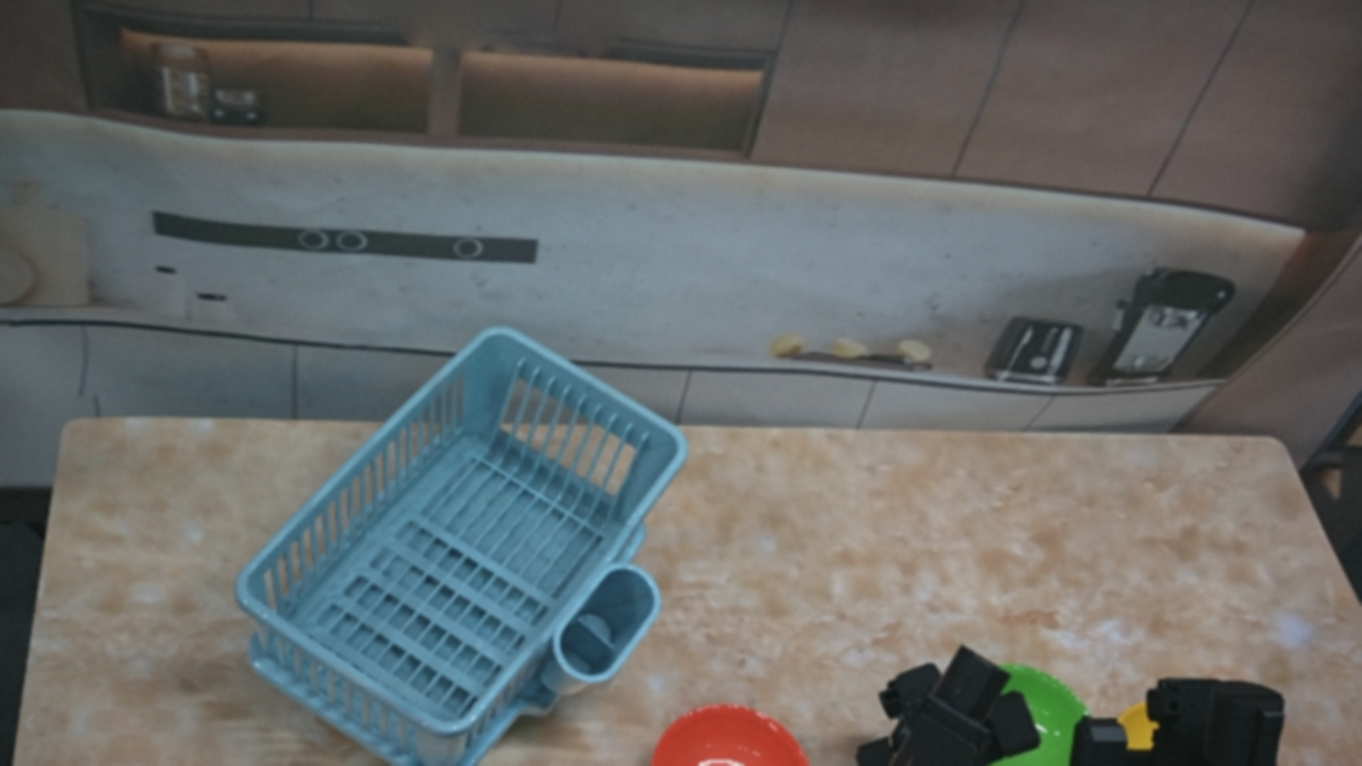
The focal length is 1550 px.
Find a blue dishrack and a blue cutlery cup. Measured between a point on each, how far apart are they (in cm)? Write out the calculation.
Blue dishrack: at (424, 586), depth ≈ 168.7 cm
Blue cutlery cup: at (591, 642), depth ≈ 161.9 cm
Difference across the image ≈ 19.2 cm
Depth difference = 168.7 - 161.9 = 6.8 cm
Total distance = √(difference across the image² + depth difference²) = √(19.2² + 6.8²) = 20.4 cm
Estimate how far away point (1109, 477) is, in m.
2.033
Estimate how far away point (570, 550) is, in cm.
176.0
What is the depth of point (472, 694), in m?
1.603
